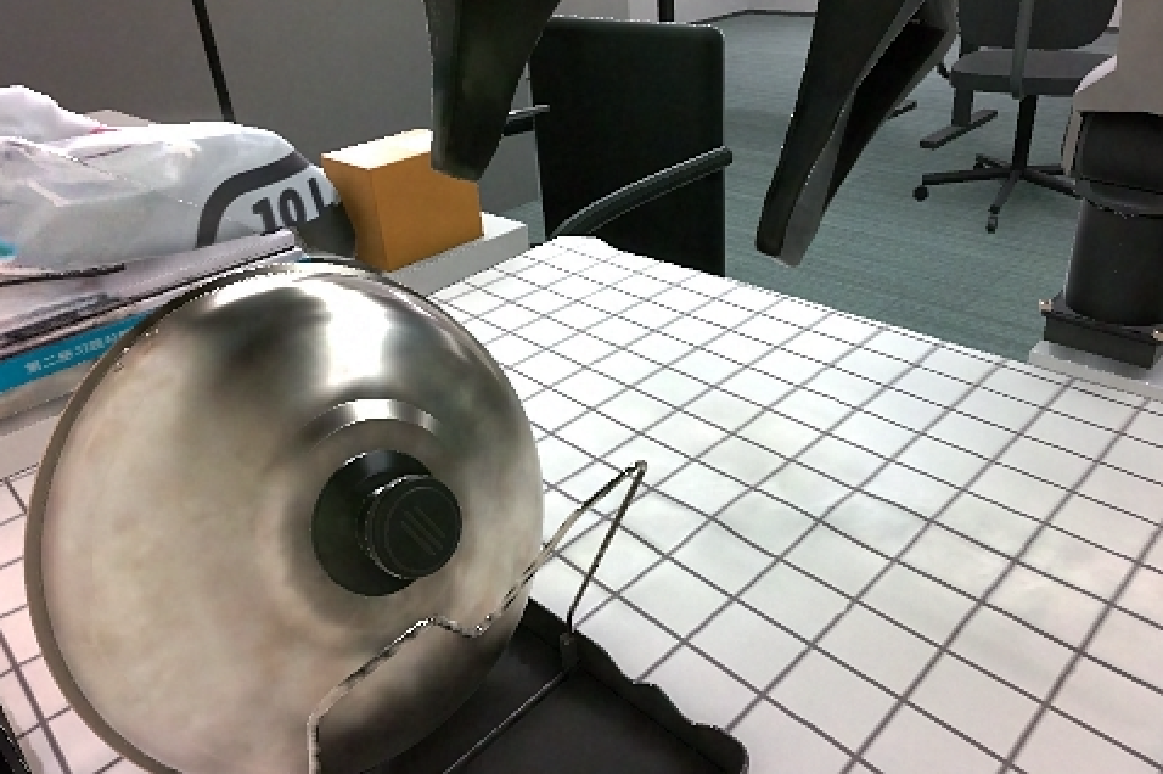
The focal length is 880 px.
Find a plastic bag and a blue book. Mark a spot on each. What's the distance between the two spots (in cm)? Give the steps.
Plastic bag: at (132, 181), depth ≈ 69.4 cm
Blue book: at (30, 368), depth ≈ 64.4 cm
Offset in the image plane ≈ 15.4 cm
Depth offset = 69.4 − 64.4 = 5.0 cm
Total distance = √(offset in the image plane² + depth offset²) = √(15.4² + 5.0²) = 16.2 cm
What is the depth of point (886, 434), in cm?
57.4
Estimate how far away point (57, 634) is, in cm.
29.4
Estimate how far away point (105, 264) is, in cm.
70.9
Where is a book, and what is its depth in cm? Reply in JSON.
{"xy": [135, 310], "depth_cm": 69.4}
